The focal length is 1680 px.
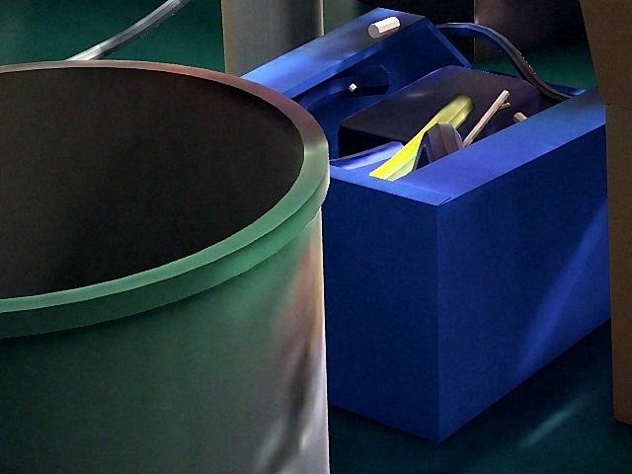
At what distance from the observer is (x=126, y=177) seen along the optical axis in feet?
1.346

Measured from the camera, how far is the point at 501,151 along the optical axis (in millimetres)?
427

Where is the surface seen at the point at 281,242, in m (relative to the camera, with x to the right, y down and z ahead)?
(-0.006, 0.001, 0.318)

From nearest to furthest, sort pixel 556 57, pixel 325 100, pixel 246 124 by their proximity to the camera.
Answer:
1. pixel 246 124
2. pixel 325 100
3. pixel 556 57

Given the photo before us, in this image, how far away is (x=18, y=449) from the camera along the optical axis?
0.305 meters

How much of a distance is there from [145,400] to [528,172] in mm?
148

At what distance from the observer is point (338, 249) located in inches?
16.69

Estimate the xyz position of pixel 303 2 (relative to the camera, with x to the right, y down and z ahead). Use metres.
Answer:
(-0.004, -0.075, 0.541)

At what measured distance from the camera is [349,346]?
436 millimetres

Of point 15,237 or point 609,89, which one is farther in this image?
point 15,237

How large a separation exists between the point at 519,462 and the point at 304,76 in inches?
5.19

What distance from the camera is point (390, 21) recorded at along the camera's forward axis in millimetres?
501

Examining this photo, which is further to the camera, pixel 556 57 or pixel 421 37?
pixel 556 57

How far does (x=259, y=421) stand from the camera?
33.0 centimetres

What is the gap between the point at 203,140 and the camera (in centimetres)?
39.6

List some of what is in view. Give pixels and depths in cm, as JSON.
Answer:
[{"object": "grey cable", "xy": [130, 32], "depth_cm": 63.0}]

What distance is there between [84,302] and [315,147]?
2.96 inches

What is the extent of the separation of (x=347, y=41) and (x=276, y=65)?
2.9 cm
